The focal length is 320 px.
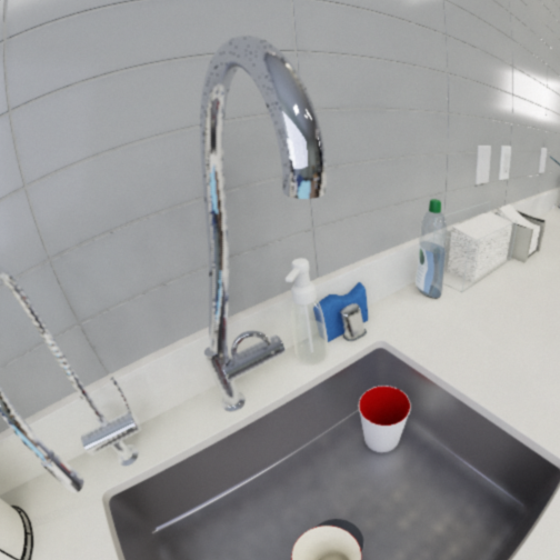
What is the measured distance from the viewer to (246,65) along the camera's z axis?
17.6cm

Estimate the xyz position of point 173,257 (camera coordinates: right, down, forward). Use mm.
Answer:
(-152, -34, 440)

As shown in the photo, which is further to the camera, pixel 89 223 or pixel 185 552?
pixel 185 552

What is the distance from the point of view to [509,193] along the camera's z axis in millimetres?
880

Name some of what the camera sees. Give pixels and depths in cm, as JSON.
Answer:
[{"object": "napkin holder", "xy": [520, 231], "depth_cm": 70.9}, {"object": "clear soap pump bottle", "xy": [309, 317], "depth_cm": 49.2}]

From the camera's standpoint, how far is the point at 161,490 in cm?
41.7

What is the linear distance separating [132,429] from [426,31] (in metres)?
0.891

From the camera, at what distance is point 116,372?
0.440 m

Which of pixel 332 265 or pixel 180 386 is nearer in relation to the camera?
pixel 180 386

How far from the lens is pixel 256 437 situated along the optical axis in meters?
0.486

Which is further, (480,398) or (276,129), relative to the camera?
(480,398)

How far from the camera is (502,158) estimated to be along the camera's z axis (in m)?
0.774

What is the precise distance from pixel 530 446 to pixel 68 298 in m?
0.684

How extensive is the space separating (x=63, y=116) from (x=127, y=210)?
0.156 m

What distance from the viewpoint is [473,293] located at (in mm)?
635

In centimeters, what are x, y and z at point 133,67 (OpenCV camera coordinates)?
(-19.5, -27.0, 31.7)

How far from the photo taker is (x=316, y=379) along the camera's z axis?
0.508 m

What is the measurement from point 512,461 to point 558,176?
1579 mm
